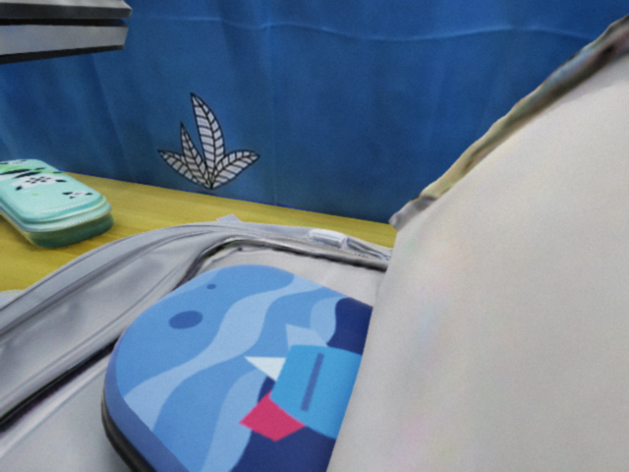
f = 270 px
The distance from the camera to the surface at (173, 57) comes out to 33.6 centimetres.
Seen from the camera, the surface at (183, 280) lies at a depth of 19.6 centimetres.
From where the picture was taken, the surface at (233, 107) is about 35.3 centimetres away.
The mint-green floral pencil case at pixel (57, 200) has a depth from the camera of 28.1 centimetres.
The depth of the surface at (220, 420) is 8.6 centimetres.
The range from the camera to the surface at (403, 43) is 28.4 centimetres.
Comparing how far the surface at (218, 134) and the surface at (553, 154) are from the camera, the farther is the surface at (218, 134).
